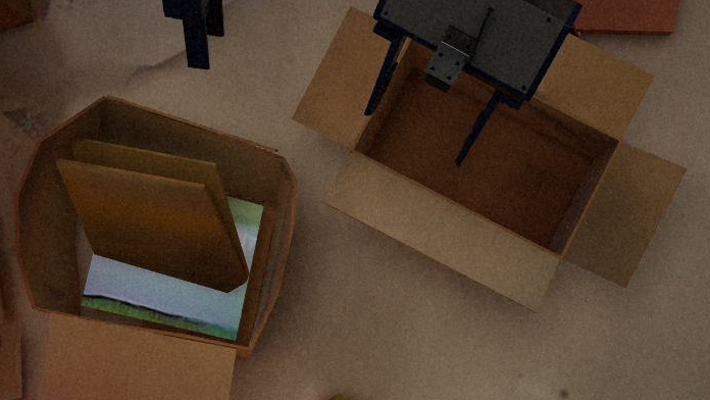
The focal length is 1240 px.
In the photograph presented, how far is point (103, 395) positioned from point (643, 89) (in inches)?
32.69

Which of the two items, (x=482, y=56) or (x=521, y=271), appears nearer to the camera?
(x=482, y=56)

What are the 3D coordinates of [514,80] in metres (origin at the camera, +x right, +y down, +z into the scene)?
(0.135, -0.102, 1.048)

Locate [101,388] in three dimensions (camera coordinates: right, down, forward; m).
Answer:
(-0.339, 0.252, 1.660)

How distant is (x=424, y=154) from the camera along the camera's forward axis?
6.243 feet

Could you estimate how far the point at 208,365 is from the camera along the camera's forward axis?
1.635m

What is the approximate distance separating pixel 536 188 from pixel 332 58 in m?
0.405

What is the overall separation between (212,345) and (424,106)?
527 mm

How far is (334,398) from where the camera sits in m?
1.864

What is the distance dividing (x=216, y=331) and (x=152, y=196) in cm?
25.6

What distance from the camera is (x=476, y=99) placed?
75.01 inches

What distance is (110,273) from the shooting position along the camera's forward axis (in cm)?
182.4

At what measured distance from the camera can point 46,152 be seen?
1.665 meters

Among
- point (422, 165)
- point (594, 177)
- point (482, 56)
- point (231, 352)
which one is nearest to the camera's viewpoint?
point (482, 56)

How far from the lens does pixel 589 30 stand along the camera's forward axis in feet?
6.191

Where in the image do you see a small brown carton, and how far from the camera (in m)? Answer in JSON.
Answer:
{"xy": [190, 207], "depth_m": 1.662}

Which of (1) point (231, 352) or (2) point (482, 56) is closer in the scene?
(2) point (482, 56)

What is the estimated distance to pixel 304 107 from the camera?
1.695m
